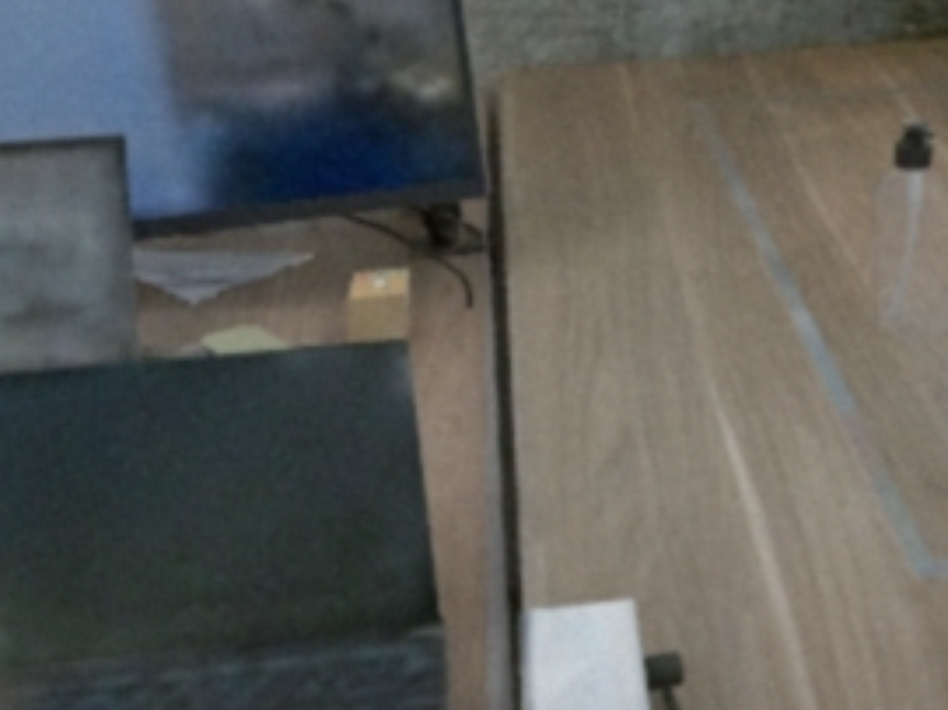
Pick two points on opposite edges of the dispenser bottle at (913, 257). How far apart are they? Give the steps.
True span ≈ 14.9 cm
Endpoints: (913, 172), (913, 339)
Apparent span = 339 - 172 = 167 px
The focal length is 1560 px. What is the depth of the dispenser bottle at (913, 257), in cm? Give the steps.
Distance from the camera = focal length * true span / apparent span = 1560 * 14.9 / 167 = 139.2 cm
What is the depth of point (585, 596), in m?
1.051
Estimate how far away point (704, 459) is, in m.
1.206
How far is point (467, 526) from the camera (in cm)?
120.4
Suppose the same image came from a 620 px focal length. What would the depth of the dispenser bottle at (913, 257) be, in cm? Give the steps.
Distance from the camera = focal length * true span / apparent span = 620 * 14.9 / 167 = 55.3 cm
